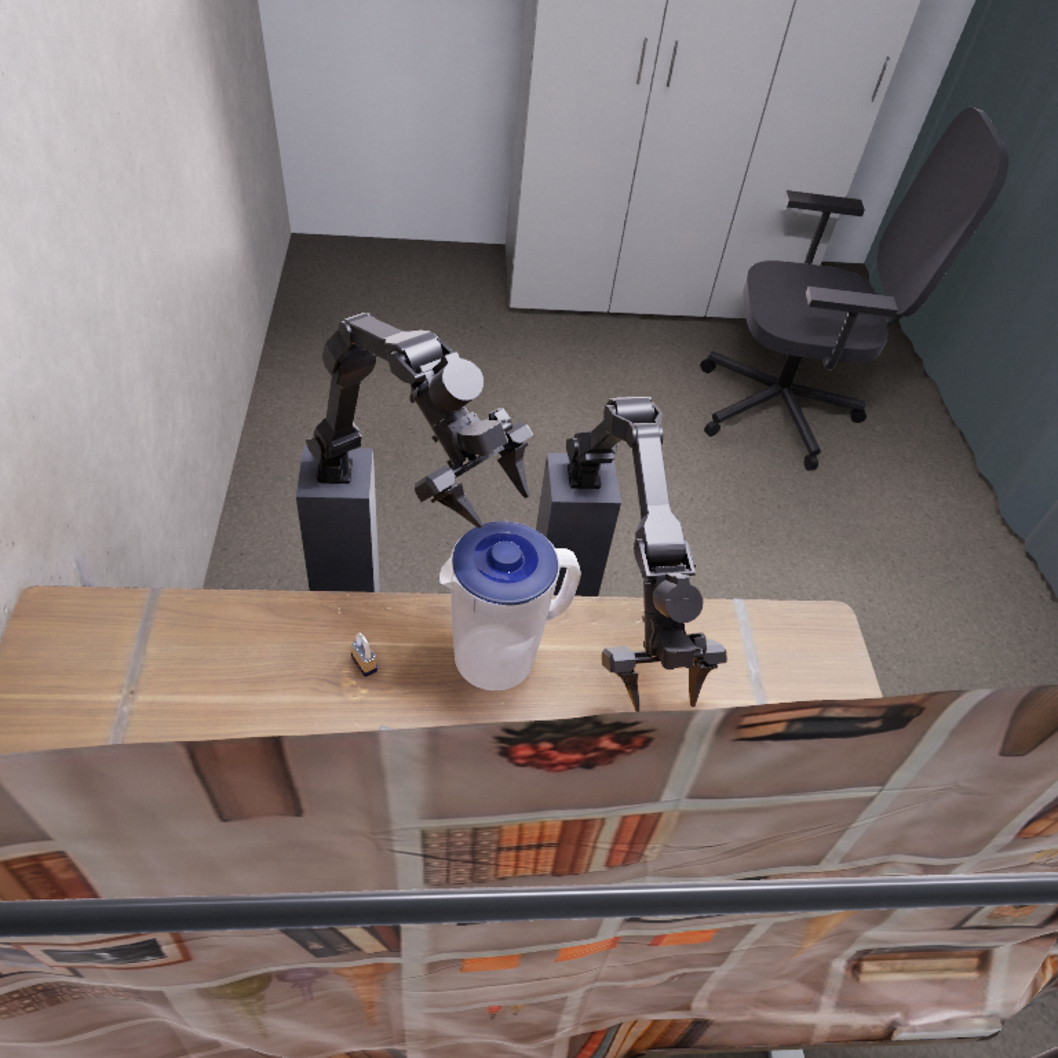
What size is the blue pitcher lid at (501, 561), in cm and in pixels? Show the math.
Physical size ≈ 15.6 cm
Opposite edges: (456, 546), (554, 579)
Size in the image = √((554 - 456)² + (579 - 546)²) = 103 px
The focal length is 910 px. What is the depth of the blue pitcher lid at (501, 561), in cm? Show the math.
Distance = focal length · physical size / size in the image = 910 · 15.6 / 103 = 137.8 cm
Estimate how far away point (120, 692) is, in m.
1.452
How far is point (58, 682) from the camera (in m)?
1.453
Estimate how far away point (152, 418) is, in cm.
220.0
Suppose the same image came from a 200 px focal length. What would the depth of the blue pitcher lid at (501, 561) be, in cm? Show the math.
Distance = focal length · physical size / size in the image = 200 · 15.6 / 103 = 30.3 cm
